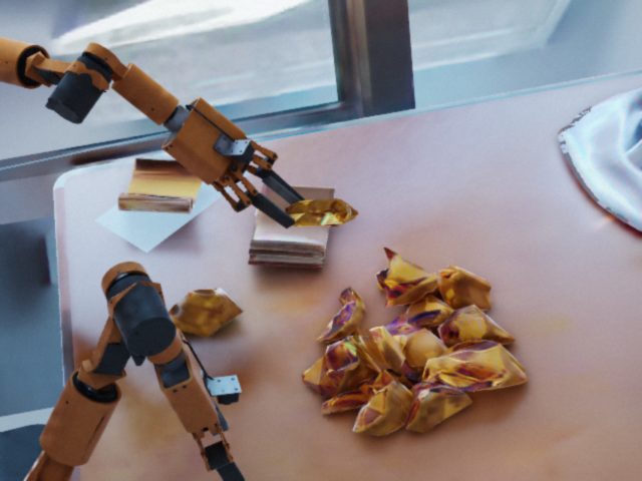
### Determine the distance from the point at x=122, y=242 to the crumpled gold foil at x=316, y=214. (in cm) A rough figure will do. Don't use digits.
Thirty-three centimetres.

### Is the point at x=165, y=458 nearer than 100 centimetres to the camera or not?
No.

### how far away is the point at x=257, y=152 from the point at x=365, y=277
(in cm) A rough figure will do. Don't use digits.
Thirty-one centimetres.

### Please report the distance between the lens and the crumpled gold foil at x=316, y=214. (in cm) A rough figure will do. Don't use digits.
Three hundred eight centimetres.

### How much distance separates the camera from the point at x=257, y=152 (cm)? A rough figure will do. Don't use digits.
Three hundred thirty-six centimetres.

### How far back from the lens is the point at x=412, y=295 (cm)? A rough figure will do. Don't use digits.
Three hundred six centimetres.

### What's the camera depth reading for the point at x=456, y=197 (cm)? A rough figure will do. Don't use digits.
Three hundred twenty-five centimetres.

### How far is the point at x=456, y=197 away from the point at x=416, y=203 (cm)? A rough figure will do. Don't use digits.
Six centimetres.

